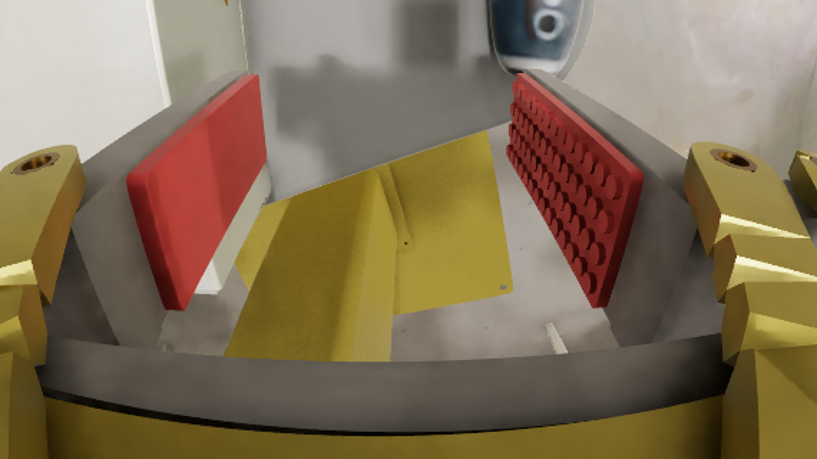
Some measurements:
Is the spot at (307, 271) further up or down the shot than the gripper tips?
down

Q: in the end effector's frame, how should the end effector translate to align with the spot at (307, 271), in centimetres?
left: 9.1 centimeters; down: 27.7 centimeters

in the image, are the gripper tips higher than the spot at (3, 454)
yes

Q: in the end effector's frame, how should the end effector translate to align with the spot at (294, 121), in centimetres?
left: 4.6 centimeters; down: 3.9 centimeters

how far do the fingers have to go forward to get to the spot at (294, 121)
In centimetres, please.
11.5 centimeters

